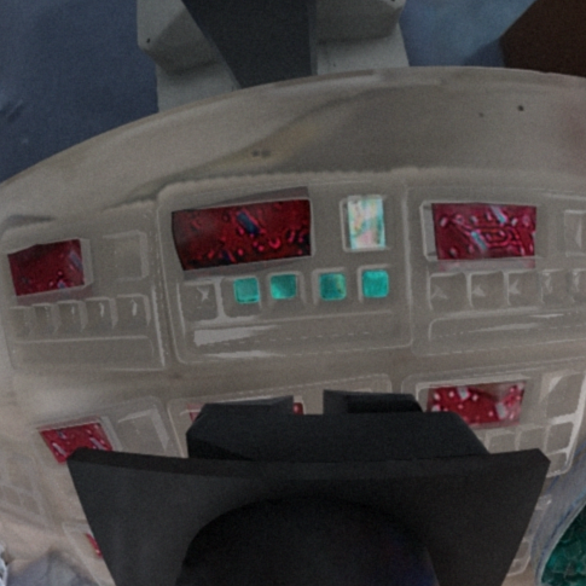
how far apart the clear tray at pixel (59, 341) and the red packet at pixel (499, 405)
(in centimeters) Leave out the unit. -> 31.9
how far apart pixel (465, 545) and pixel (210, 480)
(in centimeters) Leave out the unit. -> 5.7
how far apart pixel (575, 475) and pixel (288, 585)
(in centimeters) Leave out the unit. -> 30.9
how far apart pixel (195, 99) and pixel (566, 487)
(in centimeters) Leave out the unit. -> 81.7
